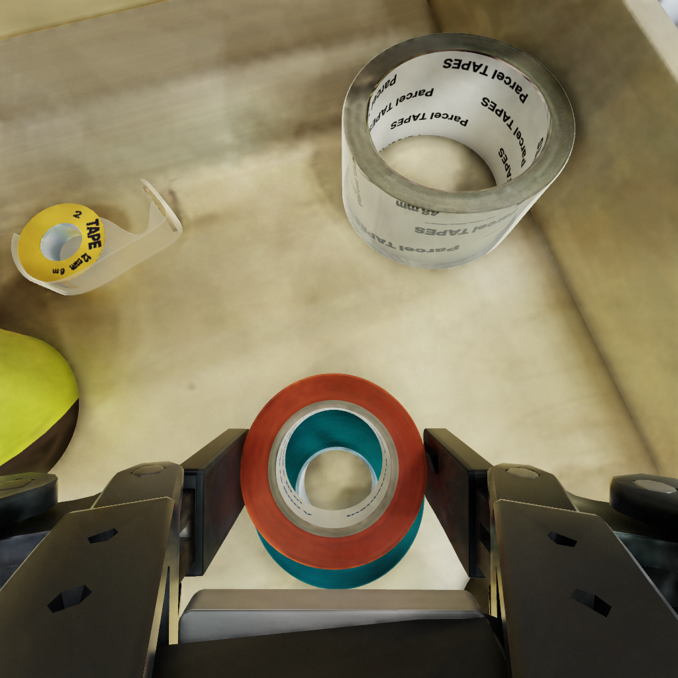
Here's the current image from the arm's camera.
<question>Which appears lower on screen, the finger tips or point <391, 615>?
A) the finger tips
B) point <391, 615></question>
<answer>B</answer>
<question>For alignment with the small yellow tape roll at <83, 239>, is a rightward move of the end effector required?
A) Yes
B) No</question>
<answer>B</answer>
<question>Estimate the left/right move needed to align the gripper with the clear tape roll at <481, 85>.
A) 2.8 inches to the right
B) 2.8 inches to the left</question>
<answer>A</answer>
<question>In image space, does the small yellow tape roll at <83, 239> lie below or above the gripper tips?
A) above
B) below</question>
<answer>A</answer>
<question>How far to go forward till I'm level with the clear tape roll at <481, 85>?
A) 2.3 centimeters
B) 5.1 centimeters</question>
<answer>B</answer>
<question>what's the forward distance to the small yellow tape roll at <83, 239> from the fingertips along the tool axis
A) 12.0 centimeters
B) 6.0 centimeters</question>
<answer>B</answer>
